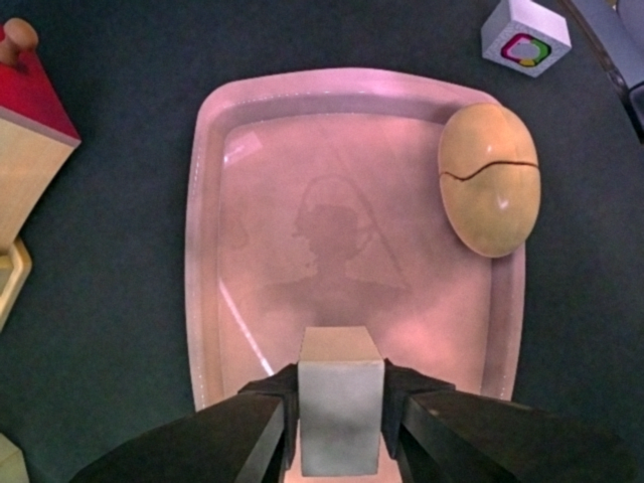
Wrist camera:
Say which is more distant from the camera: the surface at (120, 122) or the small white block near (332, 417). The surface at (120, 122)
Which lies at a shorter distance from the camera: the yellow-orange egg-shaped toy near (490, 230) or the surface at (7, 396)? The yellow-orange egg-shaped toy near (490, 230)
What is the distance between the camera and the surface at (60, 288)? Around 0.142 m
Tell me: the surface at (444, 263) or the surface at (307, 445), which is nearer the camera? The surface at (307, 445)
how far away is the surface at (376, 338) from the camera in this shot Around 0.139 m
